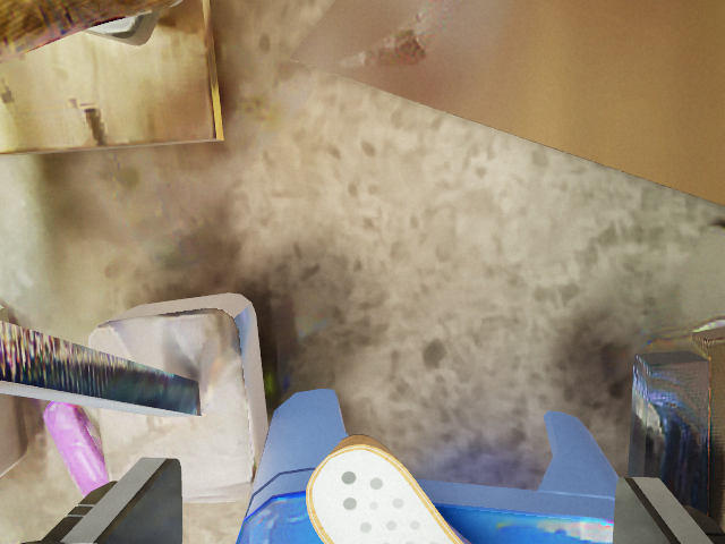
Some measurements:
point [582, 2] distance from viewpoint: 58.1 centimetres
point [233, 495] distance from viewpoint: 56.0 centimetres
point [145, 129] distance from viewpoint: 58.2 centimetres
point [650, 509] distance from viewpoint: 12.2 centimetres
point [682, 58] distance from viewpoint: 58.4 centimetres
